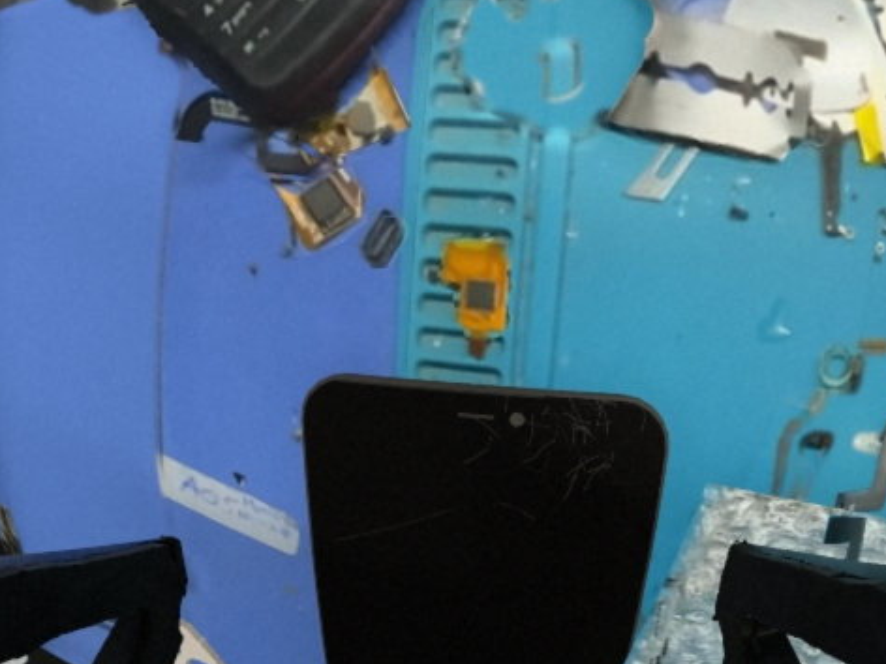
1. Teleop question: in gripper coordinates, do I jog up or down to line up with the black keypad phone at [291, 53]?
up
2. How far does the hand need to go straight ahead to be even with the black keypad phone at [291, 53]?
25 millimetres
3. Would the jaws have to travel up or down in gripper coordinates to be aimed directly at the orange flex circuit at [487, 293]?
up
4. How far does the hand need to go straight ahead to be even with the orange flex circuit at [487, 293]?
28 millimetres
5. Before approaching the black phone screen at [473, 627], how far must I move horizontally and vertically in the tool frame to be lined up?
right by 5 millimetres; down by 29 millimetres
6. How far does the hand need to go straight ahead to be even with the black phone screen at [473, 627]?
26 millimetres
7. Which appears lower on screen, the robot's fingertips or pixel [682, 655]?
pixel [682, 655]
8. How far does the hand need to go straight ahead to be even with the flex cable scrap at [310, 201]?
35 millimetres
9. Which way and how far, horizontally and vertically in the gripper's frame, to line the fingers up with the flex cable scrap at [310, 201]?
left by 27 millimetres; up by 60 millimetres
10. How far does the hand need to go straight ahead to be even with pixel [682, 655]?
18 millimetres
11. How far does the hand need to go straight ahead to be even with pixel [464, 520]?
27 millimetres
